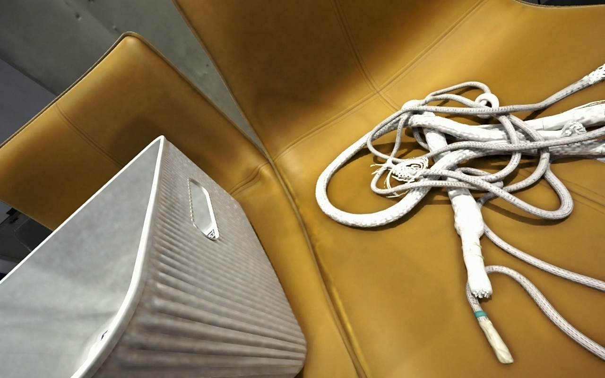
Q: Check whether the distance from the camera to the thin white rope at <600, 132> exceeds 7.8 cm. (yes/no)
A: Yes.
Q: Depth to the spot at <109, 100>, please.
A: 31.1 cm.
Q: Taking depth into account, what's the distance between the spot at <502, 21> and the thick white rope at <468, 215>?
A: 30.2 cm.
